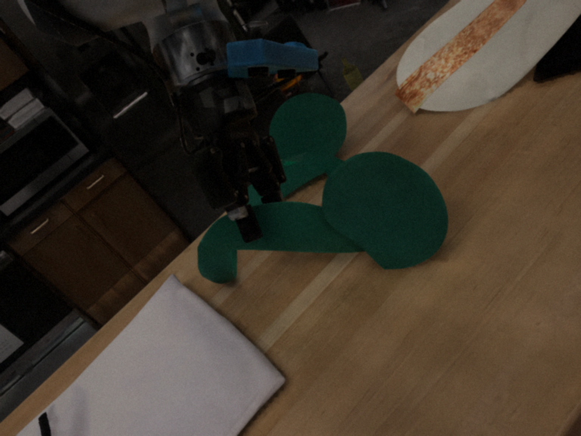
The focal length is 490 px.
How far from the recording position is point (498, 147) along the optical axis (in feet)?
1.744

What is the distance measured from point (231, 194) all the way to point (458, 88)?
35.9cm

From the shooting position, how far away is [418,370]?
38.3 centimetres

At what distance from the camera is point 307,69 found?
0.525 m

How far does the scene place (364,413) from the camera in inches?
15.00

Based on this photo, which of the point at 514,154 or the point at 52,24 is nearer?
the point at 52,24

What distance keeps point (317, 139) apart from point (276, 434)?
1.434 feet

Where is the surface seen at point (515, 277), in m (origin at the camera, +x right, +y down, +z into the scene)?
(0.184, 0.048, 0.396)

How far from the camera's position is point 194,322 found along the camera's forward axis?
0.577m

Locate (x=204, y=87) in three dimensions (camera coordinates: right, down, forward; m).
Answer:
(-0.086, -0.131, 0.487)

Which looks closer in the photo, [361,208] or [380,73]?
[361,208]

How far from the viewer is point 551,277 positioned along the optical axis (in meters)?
0.378

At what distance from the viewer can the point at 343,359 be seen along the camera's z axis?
0.434m

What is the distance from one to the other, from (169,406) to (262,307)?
0.141 metres

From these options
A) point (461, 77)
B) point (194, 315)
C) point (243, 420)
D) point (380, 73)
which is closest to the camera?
point (243, 420)

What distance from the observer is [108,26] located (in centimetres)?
42.5

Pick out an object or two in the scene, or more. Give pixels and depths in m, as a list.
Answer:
- white flat panel (458, 53): 0.657 m

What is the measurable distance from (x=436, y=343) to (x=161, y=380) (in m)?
0.302
